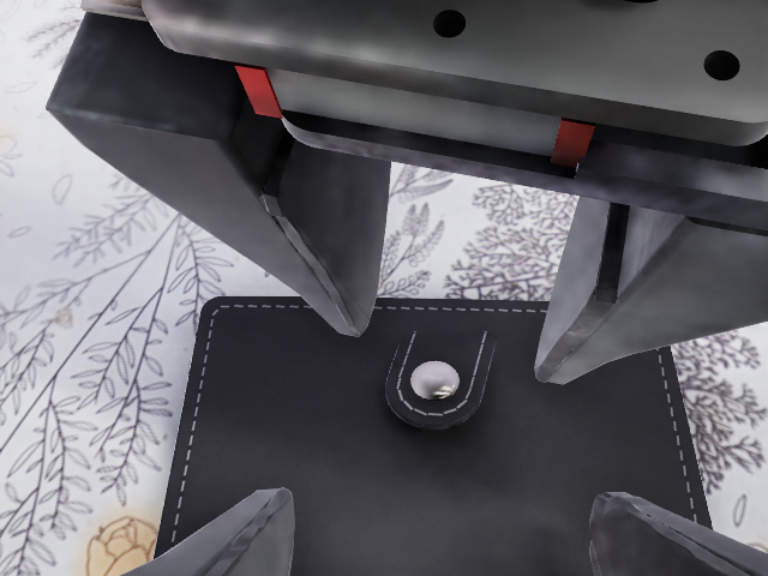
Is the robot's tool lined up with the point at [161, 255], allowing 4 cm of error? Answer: no
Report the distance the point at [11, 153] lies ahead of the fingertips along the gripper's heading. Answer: 13.2 cm forward.
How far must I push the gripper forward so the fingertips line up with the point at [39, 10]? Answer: About 20.0 cm, forward only.
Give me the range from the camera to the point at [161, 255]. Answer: I'd estimate 20.5 cm.
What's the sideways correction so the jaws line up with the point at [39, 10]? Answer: From here, 13.3 cm left.
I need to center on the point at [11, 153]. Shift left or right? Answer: Left, judging by the image.
